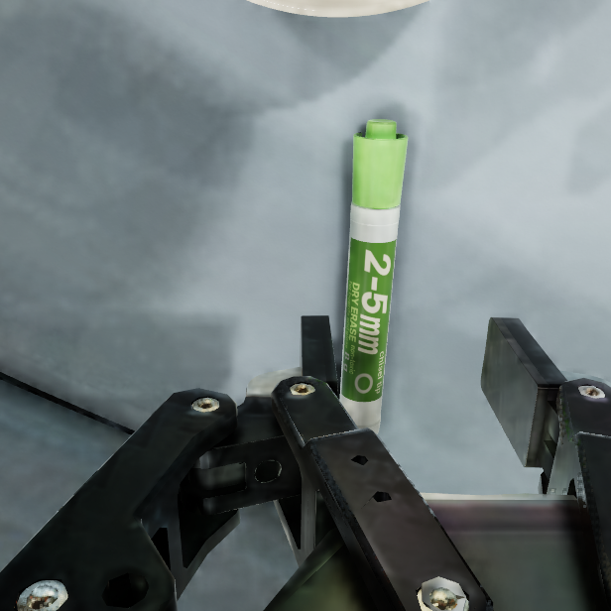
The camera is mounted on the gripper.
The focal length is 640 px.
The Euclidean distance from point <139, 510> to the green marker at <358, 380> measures 0.15 m.
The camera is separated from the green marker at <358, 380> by 0.24 m.
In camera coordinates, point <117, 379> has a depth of 0.26 m.
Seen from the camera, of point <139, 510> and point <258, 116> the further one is point <258, 116>.
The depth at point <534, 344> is 0.15 m.
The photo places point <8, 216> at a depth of 0.22 m.
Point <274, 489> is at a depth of 0.12 m.
